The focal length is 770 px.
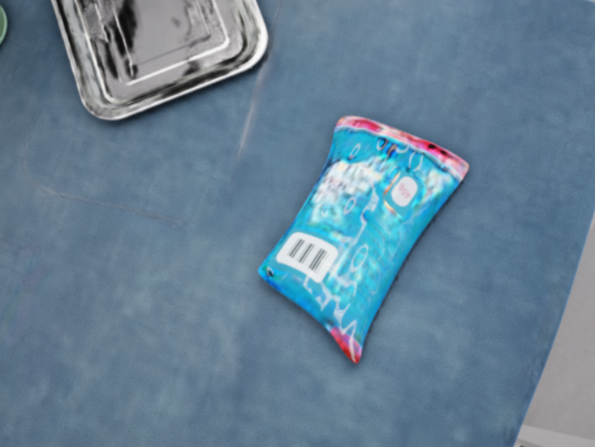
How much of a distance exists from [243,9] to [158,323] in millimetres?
305

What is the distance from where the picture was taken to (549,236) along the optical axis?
662mm

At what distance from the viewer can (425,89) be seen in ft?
2.310

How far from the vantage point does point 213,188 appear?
708mm

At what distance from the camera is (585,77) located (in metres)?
0.689

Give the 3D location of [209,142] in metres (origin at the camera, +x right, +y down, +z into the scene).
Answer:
(-0.082, -0.076, 0.718)

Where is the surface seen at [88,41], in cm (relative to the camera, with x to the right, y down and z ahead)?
(-20.7, -18.0, 75.5)

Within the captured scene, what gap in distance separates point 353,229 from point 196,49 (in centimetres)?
24.2

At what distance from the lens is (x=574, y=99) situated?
2.249 feet

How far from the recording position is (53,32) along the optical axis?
76.4 cm

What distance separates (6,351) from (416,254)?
37.9 centimetres

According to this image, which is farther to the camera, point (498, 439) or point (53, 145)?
point (53, 145)

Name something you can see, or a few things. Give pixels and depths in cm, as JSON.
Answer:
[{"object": "blue snack bag", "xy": [358, 232], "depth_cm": 64.7}]

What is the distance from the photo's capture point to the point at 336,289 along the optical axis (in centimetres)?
64.7

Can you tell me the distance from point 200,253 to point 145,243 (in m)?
0.053

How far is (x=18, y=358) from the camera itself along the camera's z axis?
0.694 m

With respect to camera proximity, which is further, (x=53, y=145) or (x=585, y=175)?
(x=53, y=145)

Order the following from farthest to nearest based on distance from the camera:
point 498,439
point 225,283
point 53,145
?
1. point 53,145
2. point 225,283
3. point 498,439
